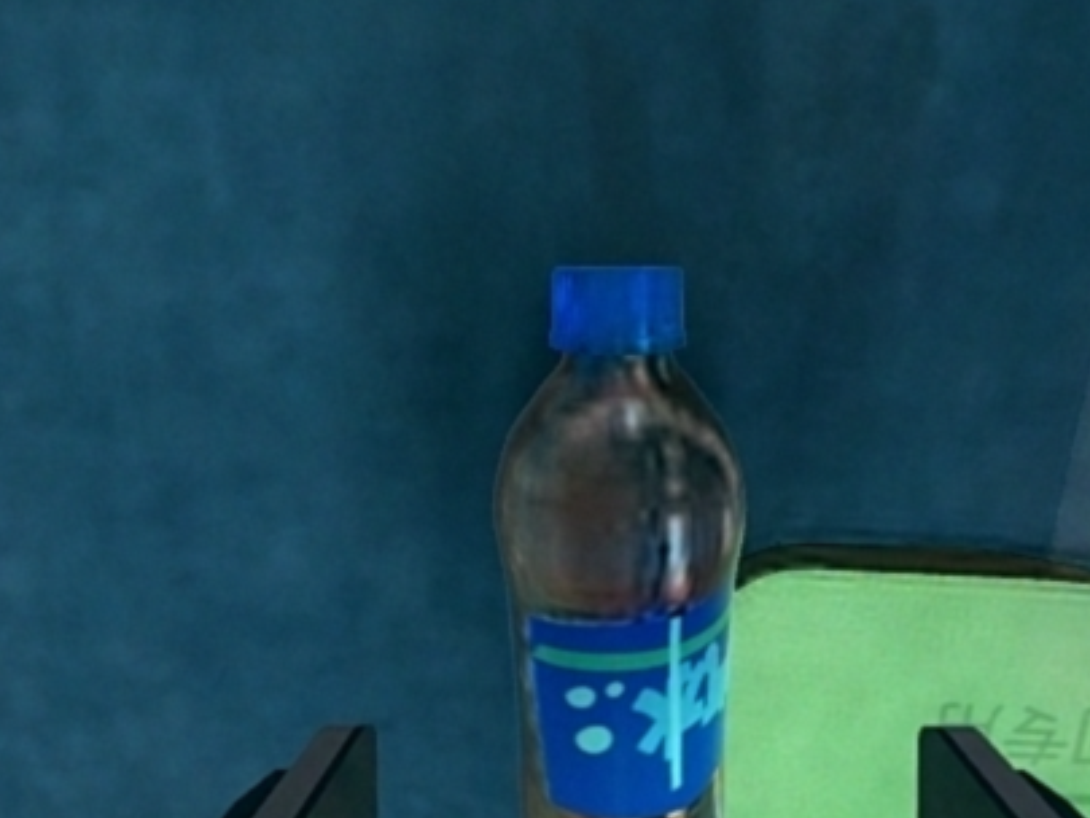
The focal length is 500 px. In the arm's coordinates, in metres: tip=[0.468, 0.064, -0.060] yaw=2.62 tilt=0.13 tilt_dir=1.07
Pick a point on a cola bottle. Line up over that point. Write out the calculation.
Cola bottle: pixel (625, 587)
Where the gripper would land: (640, 676)
Gap right in the picture: about -0.003 m
Gap up in the picture: about 0.021 m
Picture right, in the arm's axes = (cos(yaw), sin(yaw)) = (cos(2.62), sin(2.62)) = (-0.867, 0.498)
Picture up, in the arm's axes = (-sin(yaw), cos(yaw)) = (-0.498, -0.867)
Move = gap right * picture right + gap up * picture up = -0.003 * (-0.867, 0.498) + 0.021 * (-0.498, -0.867) = (-0.008, -0.020) m
Target = tip + move = (0.468, 0.064) + (-0.008, -0.020) = (0.460, 0.044) m
Distance to move = sqrt((-0.008)^2 + (-0.020)^2) = 0.022 m
Lined up before moving (within 0.02 m)? 0.022 >= 0.02, so no
